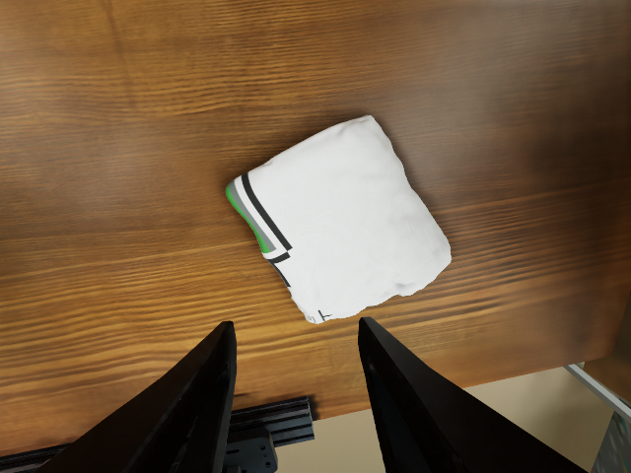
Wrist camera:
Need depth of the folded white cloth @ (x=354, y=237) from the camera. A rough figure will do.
0.24 m
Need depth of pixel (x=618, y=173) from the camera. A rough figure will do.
0.29 m
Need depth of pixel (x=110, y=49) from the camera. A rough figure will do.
0.21 m
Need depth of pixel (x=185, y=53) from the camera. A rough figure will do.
0.21 m
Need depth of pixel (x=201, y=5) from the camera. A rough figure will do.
0.20 m
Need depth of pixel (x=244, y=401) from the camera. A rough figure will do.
0.35 m
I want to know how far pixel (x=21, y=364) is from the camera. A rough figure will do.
0.30 m
